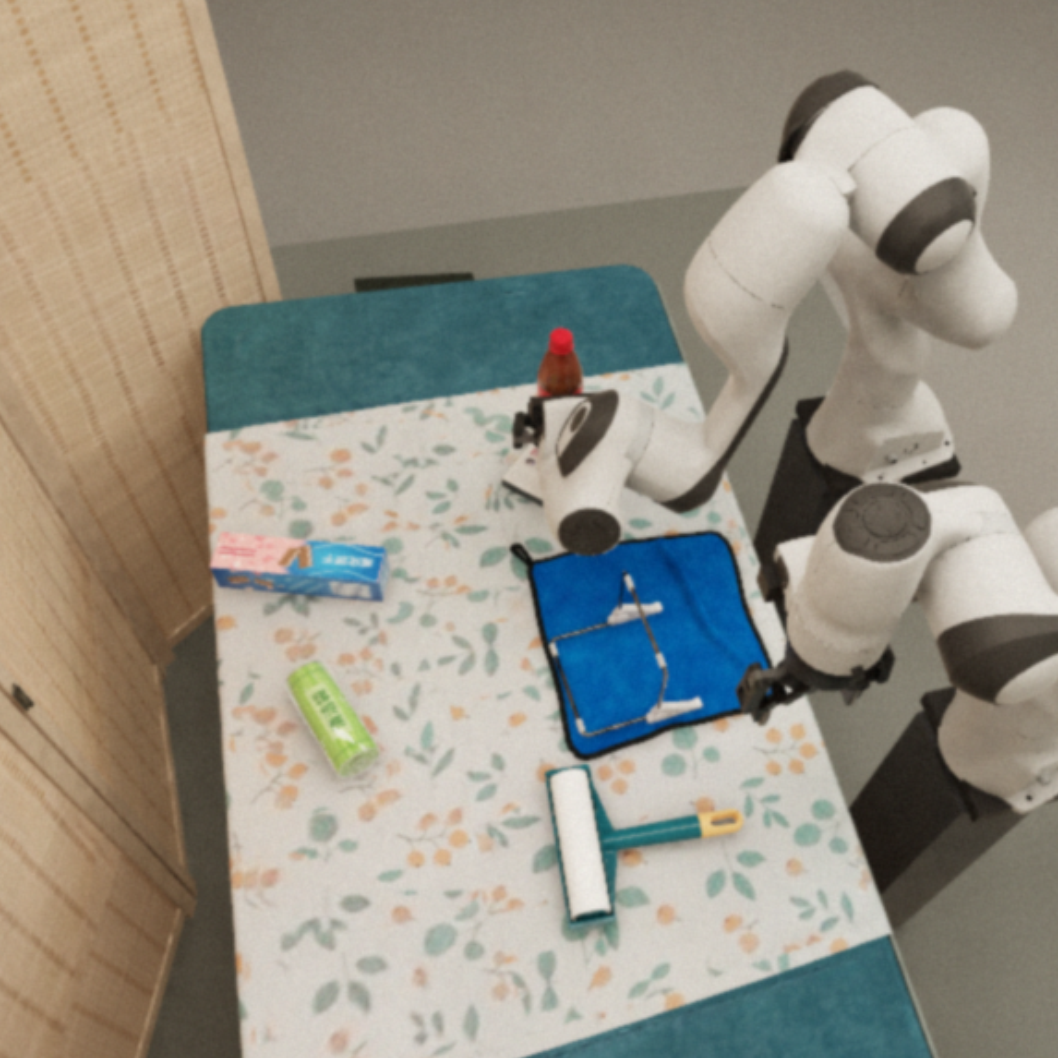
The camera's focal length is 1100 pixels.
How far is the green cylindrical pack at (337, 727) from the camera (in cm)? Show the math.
Physical size ~ 14.7 cm
Edge pixels: (300, 666), (364, 771)
Size in pixels = sqrt((364 - 300)**2 + (771 - 666)**2) = 123 px
Depth = focal length * physical size / size in pixels = 1100 * 14.7 / 123 = 131.5 cm
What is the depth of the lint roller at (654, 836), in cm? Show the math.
Physical size ~ 22.3 cm
Edge pixels: (557, 852), (743, 823)
Size in pixels = sqrt((743 - 557)**2 + (852 - 823)**2) = 188 px
Depth = focal length * physical size / size in pixels = 1100 * 22.3 / 188 = 130.5 cm
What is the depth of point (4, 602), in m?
1.286
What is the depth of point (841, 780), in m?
2.145
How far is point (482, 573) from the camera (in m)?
1.477
